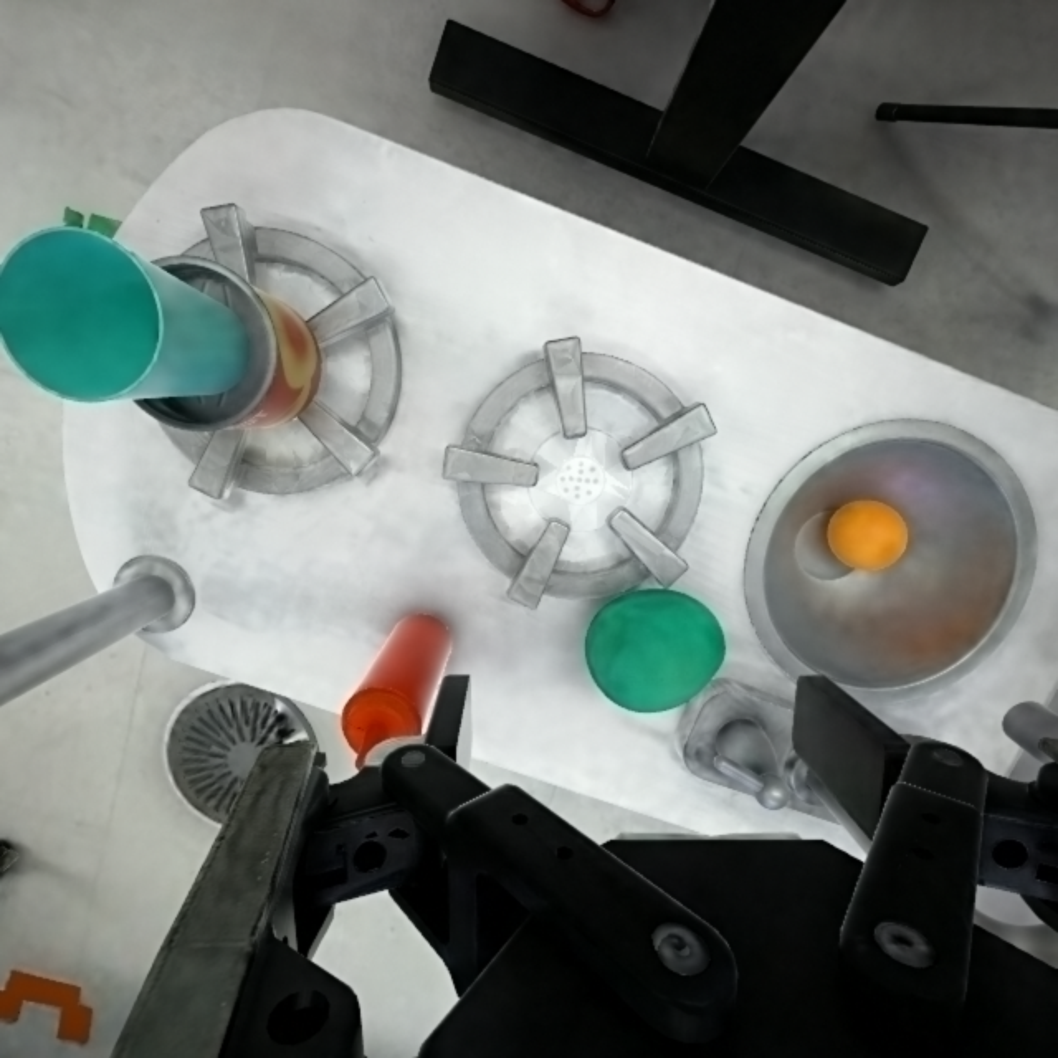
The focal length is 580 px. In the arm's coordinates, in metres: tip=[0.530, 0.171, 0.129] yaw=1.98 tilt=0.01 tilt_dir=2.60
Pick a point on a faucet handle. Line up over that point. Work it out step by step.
Faucet handle: at (741, 739)
Where the gripper would land: (572, 561)
Offset right in the image ≈ 0.089 m
Offset up in the image ≈ -0.092 m
Image right, in the arm's axes = (cos(yaw), sin(yaw)) = (cos(1.98), sin(1.98)) = (-0.398, 0.917)
Image up, in the arm's axes = (-sin(yaw), cos(yaw)) = (-0.917, -0.398)
Move = offset right × image right + offset up × image up = 0.089 × (-0.398, 0.917) + (-0.092) × (-0.917, -0.398) = (0.049, 0.118) m
Goal = tip + move = (0.530, 0.171) + (0.049, 0.118) = (0.579, 0.289) m
Length of the move = √(0.049² + 0.118²) = 0.128 m
Lined up already (within 0.02 m)? 0.128 ≥ 0.02, so no
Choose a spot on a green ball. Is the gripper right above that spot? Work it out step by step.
Green ball: at (676, 648)
Where the gripper would land: (572, 561)
Offset right in the image ≈ 0.043 m
Offset up in the image ≈ -0.029 m
Image right, in the arm's axes = (cos(yaw), sin(yaw)) = (cos(1.98), sin(1.98)) = (-0.398, 0.917)
Image up, in the arm's axes = (-sin(yaw), cos(yaw)) = (-0.917, -0.398)
Move = offset right × image right + offset up × image up = 0.043 × (-0.398, 0.917) + (-0.029) × (-0.917, -0.398) = (0.009, 0.051) m
Goal = tip + move = (0.530, 0.171) + (0.009, 0.051) = (0.539, 0.222) m
Length of the move = √(0.009² + 0.051²) = 0.052 m
Lined up (within 0.02 m)? 0.052 ≥ 0.02, so no
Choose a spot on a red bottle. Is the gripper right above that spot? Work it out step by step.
Red bottle: at (424, 650)
Where the gripper would land: (572, 561)
Offset right in the image ≈ -0.078 m
Offset up in the image ≈ -0.036 m
Image right, in the arm's axes = (cos(yaw), sin(yaw)) = (cos(1.98), sin(1.98)) = (-0.398, 0.917)
Image up, in the arm's axes = (-sin(yaw), cos(yaw)) = (-0.917, -0.398)
Move = offset right × image right + offset up × image up = -0.078 × (-0.398, 0.917) + (-0.036) × (-0.917, -0.398) = (0.064, -0.057) m
Goal = tip + move = (0.530, 0.171) + (0.064, -0.057) = (0.594, 0.114) m
Length of the move = √(0.064² + (-0.057)²) = 0.086 m
Lined up (within 0.02 m)? 0.086 ≥ 0.02, so no
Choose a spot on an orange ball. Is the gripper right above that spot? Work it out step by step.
Orange ball: at (860, 528)
Where the gripper would land: (572, 561)
Offset right in the image ≈ 0.175 m
Offset up in the image ≈ 0.014 m
Image right, in the arm's axes = (cos(yaw), sin(yaw)) = (cos(1.98), sin(1.98)) = (-0.398, 0.917)
Image up, in the arm's axes = (-sin(yaw), cos(yaw)) = (-0.917, -0.398)
Move = offset right × image right + offset up × image up = 0.175 × (-0.398, 0.917) + 0.014 × (-0.917, -0.398) = (-0.082, 0.155) m
Goal = tip + move = (0.530, 0.171) + (-0.082, 0.155) = (0.448, 0.326) m
Length of the move = √((-0.082)² + 0.155²) = 0.175 m
Lined up (within 0.02 m)? 0.175 ≥ 0.02, so no
